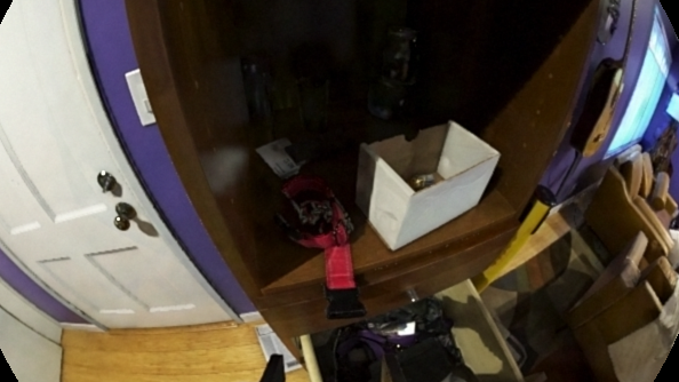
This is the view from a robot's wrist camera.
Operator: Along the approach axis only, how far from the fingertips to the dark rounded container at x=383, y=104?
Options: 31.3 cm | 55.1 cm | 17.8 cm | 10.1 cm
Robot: 31.3 cm
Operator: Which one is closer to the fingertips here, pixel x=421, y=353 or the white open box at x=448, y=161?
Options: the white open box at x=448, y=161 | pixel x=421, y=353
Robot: the white open box at x=448, y=161
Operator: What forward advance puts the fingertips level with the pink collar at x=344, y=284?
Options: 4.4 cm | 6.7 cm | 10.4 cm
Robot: 10.4 cm
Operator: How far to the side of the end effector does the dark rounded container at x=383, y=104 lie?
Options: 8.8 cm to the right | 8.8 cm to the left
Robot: 8.8 cm to the right
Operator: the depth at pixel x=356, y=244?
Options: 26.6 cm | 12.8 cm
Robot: 26.6 cm
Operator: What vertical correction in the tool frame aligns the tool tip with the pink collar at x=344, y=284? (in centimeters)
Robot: 1.8 cm up
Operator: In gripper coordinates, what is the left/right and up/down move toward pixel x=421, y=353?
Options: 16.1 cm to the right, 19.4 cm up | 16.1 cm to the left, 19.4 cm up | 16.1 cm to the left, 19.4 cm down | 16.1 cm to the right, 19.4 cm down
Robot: 16.1 cm to the right, 19.4 cm down
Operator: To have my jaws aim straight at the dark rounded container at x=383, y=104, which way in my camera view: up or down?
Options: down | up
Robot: up
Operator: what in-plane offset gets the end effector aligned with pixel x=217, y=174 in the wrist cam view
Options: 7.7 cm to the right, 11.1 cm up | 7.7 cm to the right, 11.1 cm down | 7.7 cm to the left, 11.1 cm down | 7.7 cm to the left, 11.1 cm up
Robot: 7.7 cm to the left, 11.1 cm up
